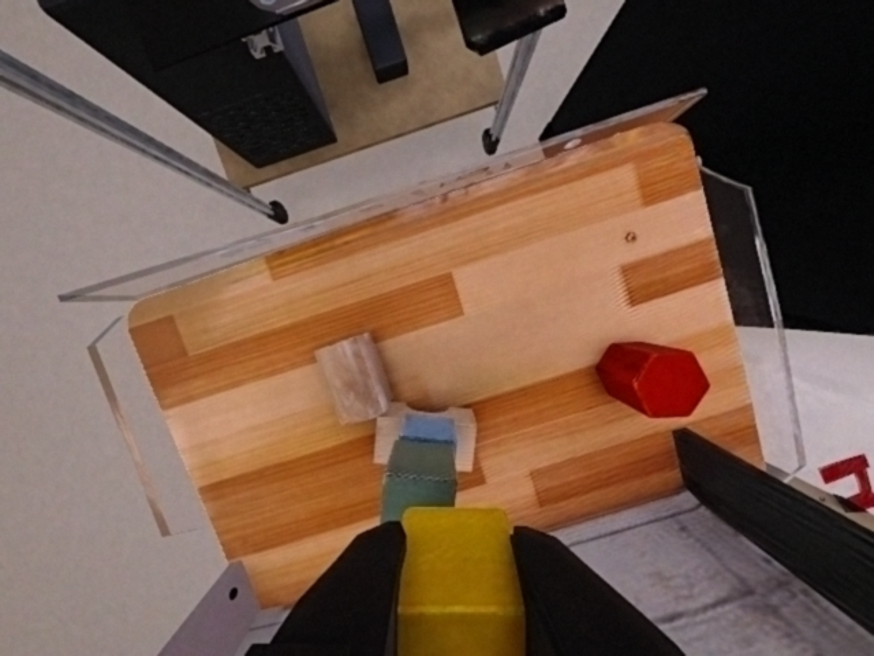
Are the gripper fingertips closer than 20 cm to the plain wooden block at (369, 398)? Yes
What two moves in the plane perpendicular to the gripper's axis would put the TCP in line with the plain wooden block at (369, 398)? Left 4.5 cm and up 3.2 cm
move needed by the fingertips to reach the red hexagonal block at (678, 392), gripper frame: Right 12.8 cm, up 3.6 cm and forward 8.6 cm
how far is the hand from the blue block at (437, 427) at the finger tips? 8.9 cm
